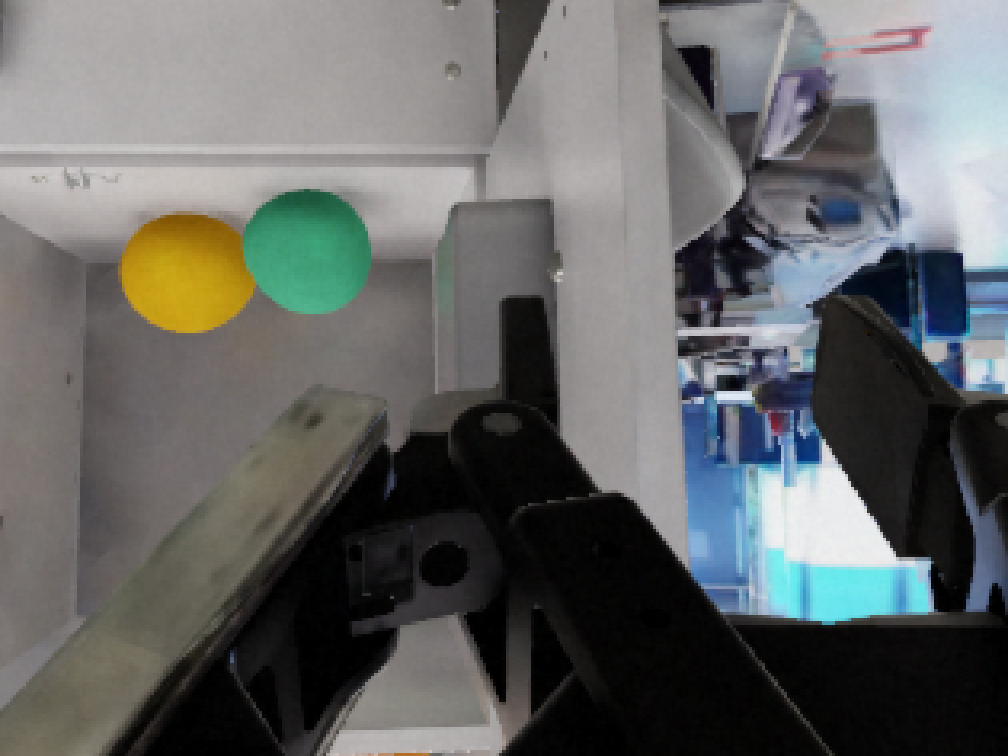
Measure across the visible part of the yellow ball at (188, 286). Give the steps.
Physical span ≈ 6.3 cm
Opposite edges: (188, 212), (188, 333)
Span in the image = 333 - 212 = 121 px
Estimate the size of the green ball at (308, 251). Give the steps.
Physical span ≈ 5.9 cm
Opposite edges: (244, 251), (371, 251)
Span in the image = 371 - 244 = 127 px
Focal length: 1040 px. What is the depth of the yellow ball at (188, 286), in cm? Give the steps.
Distance from the camera = focal length · physical span / span in the image = 1040 · 6.3 / 121 = 54.1 cm
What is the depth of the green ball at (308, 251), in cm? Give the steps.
Distance from the camera = focal length · physical span / span in the image = 1040 · 5.9 / 127 = 48.3 cm
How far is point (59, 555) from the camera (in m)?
0.643
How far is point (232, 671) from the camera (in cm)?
8.4
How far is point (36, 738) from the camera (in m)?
0.072
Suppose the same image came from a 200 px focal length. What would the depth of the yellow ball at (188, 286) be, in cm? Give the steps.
Distance from the camera = focal length · physical span / span in the image = 200 · 6.3 / 121 = 10.4 cm
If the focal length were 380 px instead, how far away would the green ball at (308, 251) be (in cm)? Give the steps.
Distance from the camera = focal length · physical span / span in the image = 380 · 5.9 / 127 = 17.7 cm
